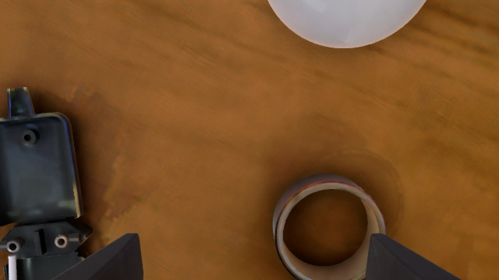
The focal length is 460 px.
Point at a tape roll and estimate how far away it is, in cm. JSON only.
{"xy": [294, 264], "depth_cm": 18.0}
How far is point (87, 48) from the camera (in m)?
0.187
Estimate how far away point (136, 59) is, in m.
0.187
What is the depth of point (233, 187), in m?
0.192
